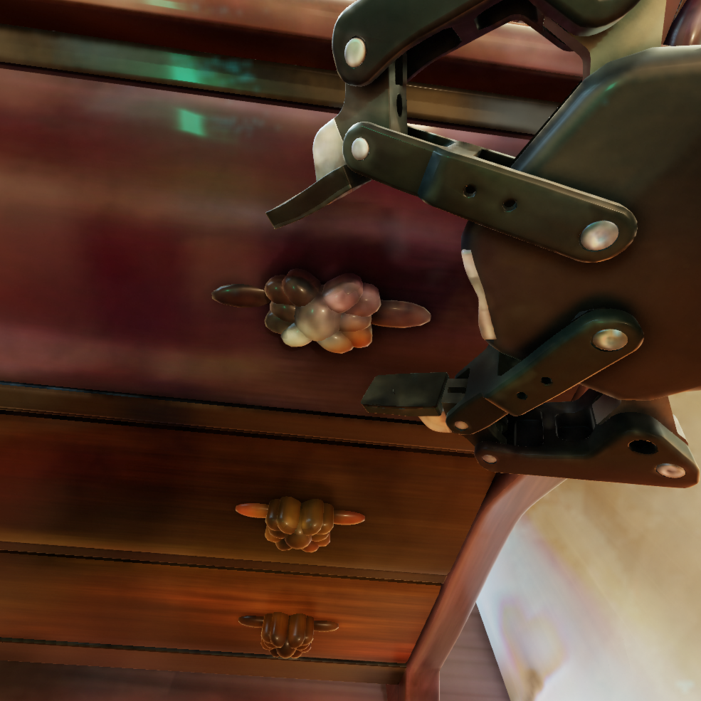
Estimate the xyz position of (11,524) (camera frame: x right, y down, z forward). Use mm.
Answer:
(-365, 181, 299)

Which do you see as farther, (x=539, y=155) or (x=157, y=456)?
(x=157, y=456)

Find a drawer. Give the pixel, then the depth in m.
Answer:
[329, 482], 0.291 m

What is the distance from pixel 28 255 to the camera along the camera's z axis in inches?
5.70

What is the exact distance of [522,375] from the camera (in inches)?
3.45

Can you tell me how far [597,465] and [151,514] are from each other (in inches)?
14.74

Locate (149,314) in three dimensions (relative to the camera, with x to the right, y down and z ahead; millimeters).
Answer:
(-127, -25, 167)

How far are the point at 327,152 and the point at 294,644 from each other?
0.517 meters

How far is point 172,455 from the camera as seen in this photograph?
0.867 feet

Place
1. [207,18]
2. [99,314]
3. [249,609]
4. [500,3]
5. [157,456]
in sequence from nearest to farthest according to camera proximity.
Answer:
1. [500,3]
2. [207,18]
3. [99,314]
4. [157,456]
5. [249,609]

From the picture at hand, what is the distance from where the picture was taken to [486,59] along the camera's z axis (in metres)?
0.108

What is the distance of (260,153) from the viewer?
130 millimetres

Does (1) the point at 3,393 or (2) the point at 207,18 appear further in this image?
(1) the point at 3,393

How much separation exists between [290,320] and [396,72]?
11.6 centimetres

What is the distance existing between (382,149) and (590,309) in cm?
6.6

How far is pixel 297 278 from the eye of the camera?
14.8 cm

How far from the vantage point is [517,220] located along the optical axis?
0.210 ft

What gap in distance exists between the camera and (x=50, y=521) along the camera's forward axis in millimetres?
300
